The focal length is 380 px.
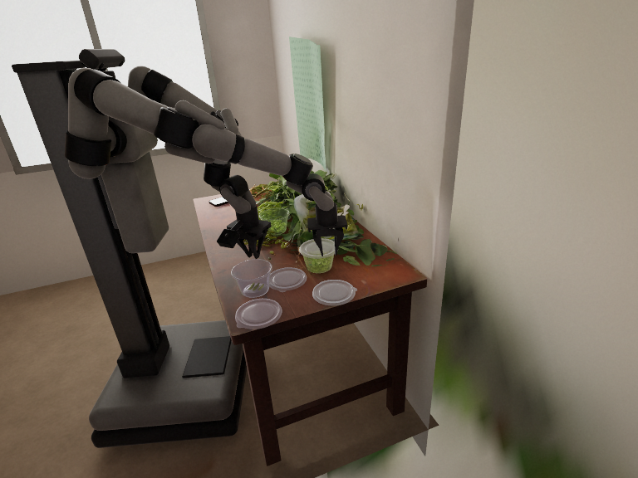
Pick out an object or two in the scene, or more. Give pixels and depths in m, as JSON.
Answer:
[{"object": "translucent lid", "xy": [321, 291], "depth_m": 1.088}, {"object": "clear plastic bowl", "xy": [275, 217], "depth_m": 1.499}, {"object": "clear tub", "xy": [257, 275], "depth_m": 1.151}]

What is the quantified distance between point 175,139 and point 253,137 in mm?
1712

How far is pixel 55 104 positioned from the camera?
987 millimetres

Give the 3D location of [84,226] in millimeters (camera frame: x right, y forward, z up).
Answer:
(-698, 1140, 36)

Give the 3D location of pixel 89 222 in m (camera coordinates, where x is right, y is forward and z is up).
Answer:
(-0.680, 1.136, 0.048)

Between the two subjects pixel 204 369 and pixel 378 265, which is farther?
pixel 204 369

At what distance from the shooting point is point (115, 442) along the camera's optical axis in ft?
4.209

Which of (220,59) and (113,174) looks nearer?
(113,174)

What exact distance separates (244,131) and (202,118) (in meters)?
1.673

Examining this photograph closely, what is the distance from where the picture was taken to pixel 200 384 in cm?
133.3

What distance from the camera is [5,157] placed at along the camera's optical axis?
202.2 cm

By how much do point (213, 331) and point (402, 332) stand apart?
2.605 ft

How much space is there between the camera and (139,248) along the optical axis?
114.5cm

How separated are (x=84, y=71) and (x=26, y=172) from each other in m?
1.614

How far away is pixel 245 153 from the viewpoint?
847 millimetres

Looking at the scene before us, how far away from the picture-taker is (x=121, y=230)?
3.664ft

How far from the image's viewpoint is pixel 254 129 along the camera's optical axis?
243.1 cm

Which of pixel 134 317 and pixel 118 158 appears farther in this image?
pixel 134 317
